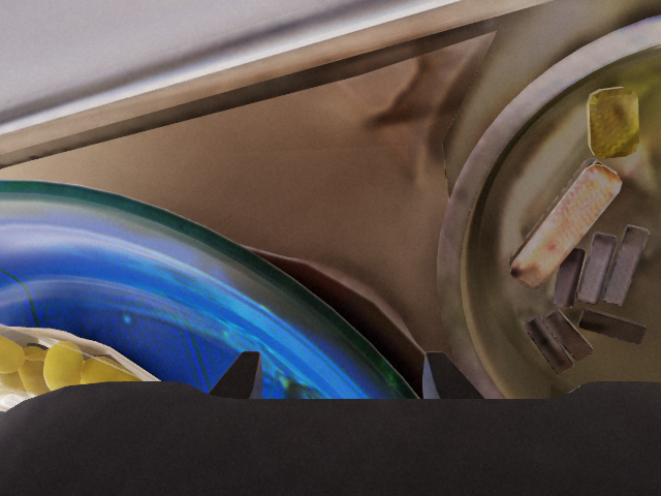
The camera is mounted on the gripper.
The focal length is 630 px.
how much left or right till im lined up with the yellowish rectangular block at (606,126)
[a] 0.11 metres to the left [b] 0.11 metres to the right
b

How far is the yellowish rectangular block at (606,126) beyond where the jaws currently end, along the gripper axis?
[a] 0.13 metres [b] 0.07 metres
a

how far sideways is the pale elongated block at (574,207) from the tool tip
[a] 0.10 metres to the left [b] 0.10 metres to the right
b

